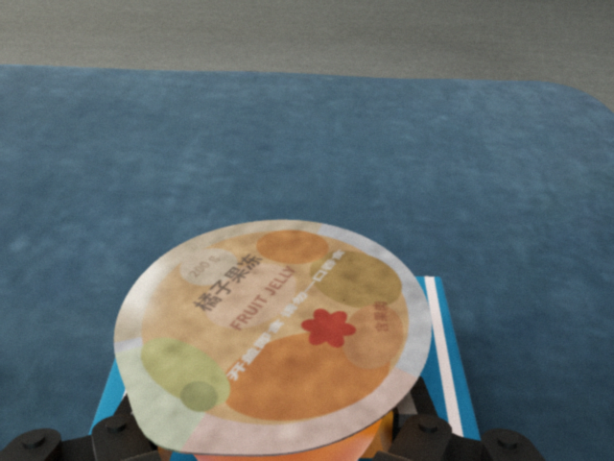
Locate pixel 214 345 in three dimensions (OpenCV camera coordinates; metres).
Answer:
(-0.025, 0.031, 0.147)

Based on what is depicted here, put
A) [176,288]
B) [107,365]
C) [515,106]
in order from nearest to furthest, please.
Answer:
[176,288] → [107,365] → [515,106]

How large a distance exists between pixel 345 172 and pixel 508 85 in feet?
0.748

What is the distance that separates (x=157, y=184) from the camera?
39.6cm

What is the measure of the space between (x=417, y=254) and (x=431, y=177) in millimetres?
90

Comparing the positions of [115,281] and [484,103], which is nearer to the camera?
[115,281]

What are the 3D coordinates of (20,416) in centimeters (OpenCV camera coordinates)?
(-13.3, 8.6, 25.2)

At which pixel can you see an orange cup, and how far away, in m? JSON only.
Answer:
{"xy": [280, 362], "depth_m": 0.142}

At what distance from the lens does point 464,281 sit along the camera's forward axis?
0.322m

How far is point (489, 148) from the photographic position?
17.30 inches

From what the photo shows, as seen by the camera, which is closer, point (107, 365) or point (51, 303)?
point (107, 365)

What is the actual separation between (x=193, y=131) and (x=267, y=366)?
13.75 inches

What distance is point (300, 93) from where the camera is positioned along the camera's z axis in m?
0.514

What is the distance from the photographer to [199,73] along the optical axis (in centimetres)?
54.8

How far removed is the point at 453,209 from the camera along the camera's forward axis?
1.233 ft

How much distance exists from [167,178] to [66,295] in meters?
0.124

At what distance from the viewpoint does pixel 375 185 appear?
39.7cm

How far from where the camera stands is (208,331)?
15.0cm
